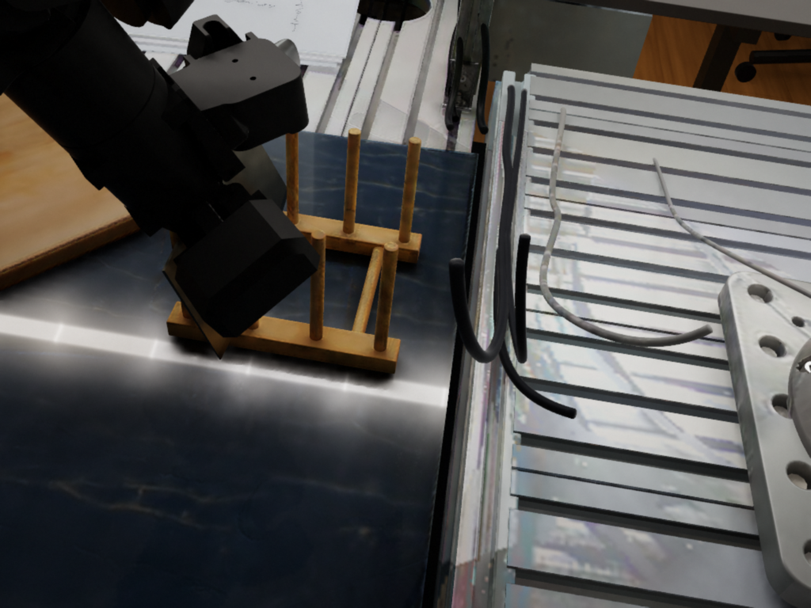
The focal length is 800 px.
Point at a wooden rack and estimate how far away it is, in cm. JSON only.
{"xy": [366, 236], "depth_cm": 60.9}
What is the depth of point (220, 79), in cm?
40.1
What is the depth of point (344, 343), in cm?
53.2
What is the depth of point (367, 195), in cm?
67.0
